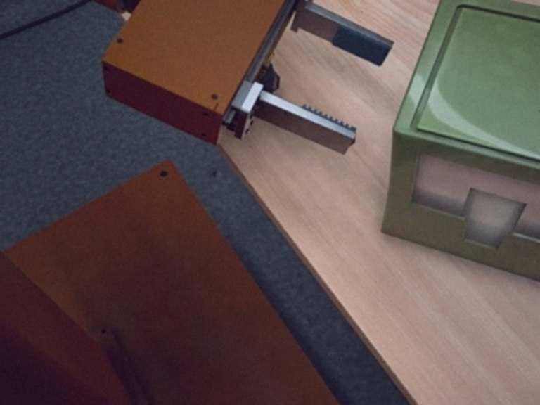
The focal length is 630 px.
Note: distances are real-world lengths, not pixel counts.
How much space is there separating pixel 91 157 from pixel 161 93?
3.078 ft

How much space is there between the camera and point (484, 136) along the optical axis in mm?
350

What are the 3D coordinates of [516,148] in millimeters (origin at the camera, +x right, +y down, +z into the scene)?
(135, -30, 345)

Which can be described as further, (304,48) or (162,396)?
(162,396)

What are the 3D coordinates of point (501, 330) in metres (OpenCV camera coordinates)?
(0.155, 0.086, 0.421)

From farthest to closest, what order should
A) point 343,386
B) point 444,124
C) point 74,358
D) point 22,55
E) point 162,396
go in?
1. point 22,55
2. point 343,386
3. point 162,396
4. point 74,358
5. point 444,124

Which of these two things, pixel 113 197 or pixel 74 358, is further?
pixel 113 197

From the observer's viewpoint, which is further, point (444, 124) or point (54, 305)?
point (54, 305)

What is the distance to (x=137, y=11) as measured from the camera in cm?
42.6

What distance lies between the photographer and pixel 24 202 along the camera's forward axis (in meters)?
1.258

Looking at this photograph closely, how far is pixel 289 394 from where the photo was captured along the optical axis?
76.2 cm

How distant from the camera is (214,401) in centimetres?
76.6

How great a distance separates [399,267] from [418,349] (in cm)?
6.0

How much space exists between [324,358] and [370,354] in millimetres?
76

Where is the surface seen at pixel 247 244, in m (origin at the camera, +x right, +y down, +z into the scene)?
(-0.041, 0.078, 1.164)

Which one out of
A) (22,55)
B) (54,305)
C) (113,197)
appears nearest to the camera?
(54,305)

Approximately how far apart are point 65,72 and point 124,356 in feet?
2.782

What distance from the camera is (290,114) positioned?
16.91 inches

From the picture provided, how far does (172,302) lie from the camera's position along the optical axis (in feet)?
2.747

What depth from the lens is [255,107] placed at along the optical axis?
41.7cm

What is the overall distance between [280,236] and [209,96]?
77.1cm

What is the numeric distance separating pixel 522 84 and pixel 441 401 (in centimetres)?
20.2

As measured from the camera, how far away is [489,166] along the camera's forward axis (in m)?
0.351
